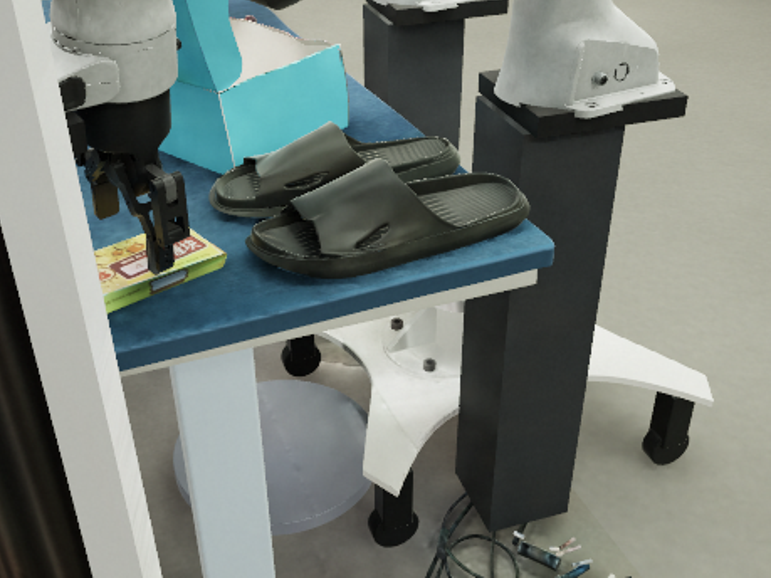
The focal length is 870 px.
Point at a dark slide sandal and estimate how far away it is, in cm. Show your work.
Position in the image: (343, 236)
Endpoints: (369, 161), (398, 265)
Size in the image = √((398 − 369)² + (265 − 161)²) = 108 px
Actual size ≈ 10.5 cm
Depth = focal length × actual size ÷ size in the image = 870 × 10.5 ÷ 108 = 84.6 cm
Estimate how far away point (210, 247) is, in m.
0.799
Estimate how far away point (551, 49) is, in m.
1.022
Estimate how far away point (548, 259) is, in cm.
82.2
